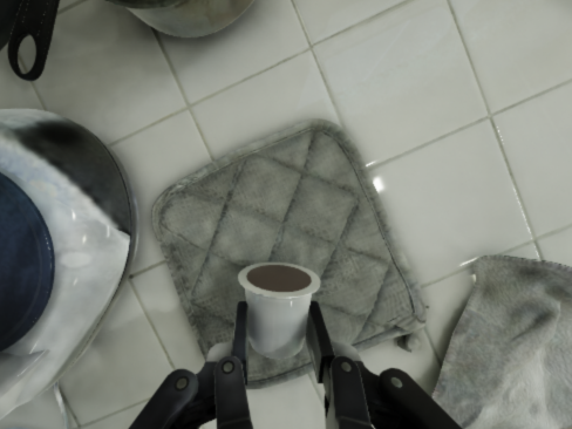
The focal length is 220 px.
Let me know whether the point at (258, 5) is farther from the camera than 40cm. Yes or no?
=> No.
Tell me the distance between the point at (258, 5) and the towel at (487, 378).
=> 34.3cm.
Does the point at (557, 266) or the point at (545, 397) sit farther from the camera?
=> The point at (545, 397).
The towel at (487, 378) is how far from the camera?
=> 18.3cm.
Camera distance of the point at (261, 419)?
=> 18.8cm.
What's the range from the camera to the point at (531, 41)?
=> 21.7cm.
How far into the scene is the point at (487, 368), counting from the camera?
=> 18.3cm.
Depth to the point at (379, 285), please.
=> 19.2cm.
